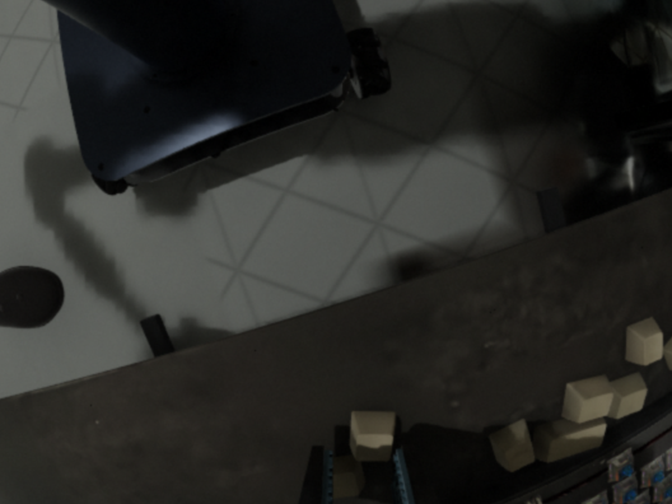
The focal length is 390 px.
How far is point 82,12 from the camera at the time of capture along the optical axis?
0.953 feet

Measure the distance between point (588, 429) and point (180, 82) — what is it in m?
0.639

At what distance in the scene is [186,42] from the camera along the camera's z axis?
1.496ft

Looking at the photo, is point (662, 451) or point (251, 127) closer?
point (662, 451)

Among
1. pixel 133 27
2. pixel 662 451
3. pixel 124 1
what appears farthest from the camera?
pixel 133 27

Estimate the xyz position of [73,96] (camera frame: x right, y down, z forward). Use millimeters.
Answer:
(-460, -278, 546)

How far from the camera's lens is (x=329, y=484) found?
11.5cm

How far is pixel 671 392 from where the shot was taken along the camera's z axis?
0.495ft

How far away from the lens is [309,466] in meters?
0.123

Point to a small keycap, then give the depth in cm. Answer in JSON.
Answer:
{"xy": [374, 438], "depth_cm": 14.2}

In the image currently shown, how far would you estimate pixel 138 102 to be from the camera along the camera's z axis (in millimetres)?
549

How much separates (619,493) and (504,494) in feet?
0.220

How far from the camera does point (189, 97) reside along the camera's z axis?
54.8 cm

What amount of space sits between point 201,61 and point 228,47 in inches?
1.81

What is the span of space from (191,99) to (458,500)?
0.600 meters

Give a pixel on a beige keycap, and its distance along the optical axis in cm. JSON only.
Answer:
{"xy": [638, 336], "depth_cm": 14.0}

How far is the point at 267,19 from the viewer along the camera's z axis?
0.530 meters

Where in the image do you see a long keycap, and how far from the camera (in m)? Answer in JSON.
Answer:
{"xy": [551, 435], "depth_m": 0.145}

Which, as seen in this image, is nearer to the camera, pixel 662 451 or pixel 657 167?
pixel 662 451

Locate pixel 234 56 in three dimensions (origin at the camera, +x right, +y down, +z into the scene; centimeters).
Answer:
(-15.5, -30.0, 53.9)
